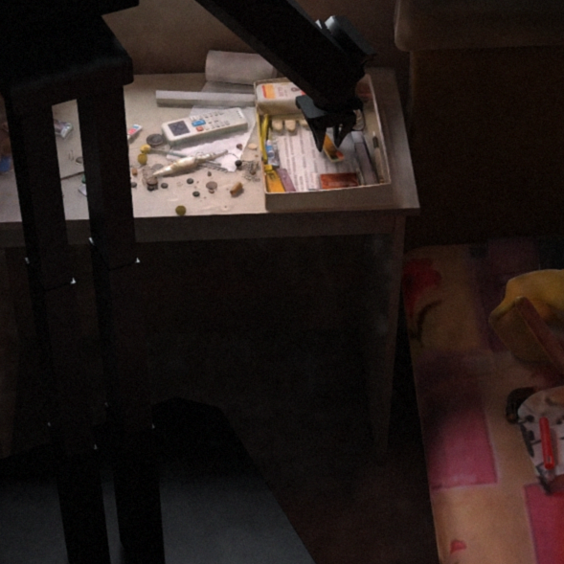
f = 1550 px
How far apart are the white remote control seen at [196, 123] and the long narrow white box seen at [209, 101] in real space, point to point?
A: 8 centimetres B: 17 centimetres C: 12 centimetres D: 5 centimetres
A
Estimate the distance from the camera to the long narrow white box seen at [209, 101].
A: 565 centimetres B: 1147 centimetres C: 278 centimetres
C
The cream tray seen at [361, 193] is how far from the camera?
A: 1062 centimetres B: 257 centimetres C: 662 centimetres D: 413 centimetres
B
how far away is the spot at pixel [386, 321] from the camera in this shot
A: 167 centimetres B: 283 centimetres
B
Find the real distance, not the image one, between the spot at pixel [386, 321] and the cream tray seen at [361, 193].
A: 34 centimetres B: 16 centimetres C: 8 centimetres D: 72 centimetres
A
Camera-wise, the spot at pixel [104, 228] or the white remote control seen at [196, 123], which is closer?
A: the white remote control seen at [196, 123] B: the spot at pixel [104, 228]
B
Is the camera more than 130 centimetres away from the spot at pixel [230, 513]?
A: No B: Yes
B
